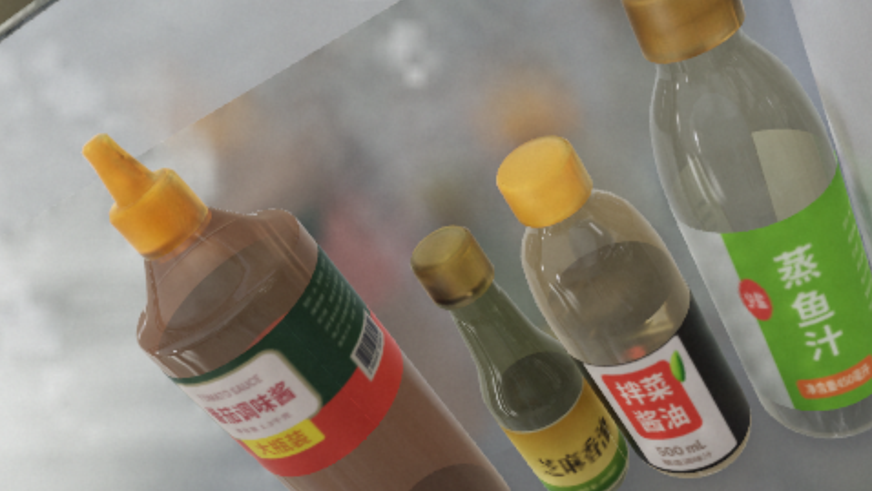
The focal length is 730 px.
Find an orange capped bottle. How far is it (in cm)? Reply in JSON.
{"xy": [613, 285], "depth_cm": 28.9}
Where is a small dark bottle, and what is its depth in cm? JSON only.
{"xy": [546, 389], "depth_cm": 33.4}
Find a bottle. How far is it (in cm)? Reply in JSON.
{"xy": [783, 303], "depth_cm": 28.8}
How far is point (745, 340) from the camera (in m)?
0.317
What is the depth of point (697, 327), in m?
0.316
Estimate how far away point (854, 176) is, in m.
0.270
